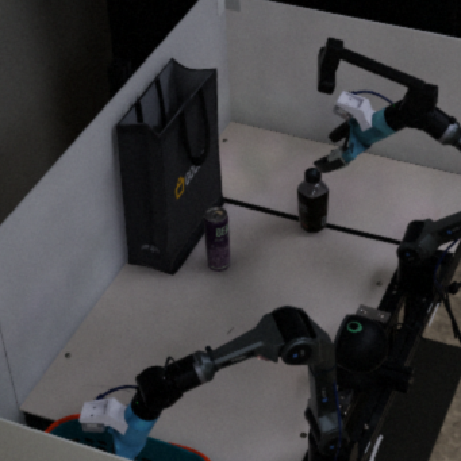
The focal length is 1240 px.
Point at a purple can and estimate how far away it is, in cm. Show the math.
Position in the image: (216, 235)
Endpoints: (215, 206), (219, 271)
Size in the image = sqrt((219 - 215)**2 + (271 - 206)**2) = 65 px
Real size ~ 15.8 cm
Distance from the camera = focal length * real size / size in the image = 1240 * 15.8 / 65 = 301.4 cm
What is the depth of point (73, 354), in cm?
270.0
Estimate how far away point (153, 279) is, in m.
2.881
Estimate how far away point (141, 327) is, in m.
2.760
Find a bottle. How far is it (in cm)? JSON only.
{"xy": [307, 203], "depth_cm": 292.7}
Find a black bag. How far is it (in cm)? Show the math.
Position in the image: (179, 150)
Endpoints: (164, 67), (177, 271)
Size in the image = sqrt((177 - 164)**2 + (271 - 67)**2) = 204 px
Real size ~ 47.4 cm
Distance from the camera = focal length * real size / size in the image = 1240 * 47.4 / 204 = 288.1 cm
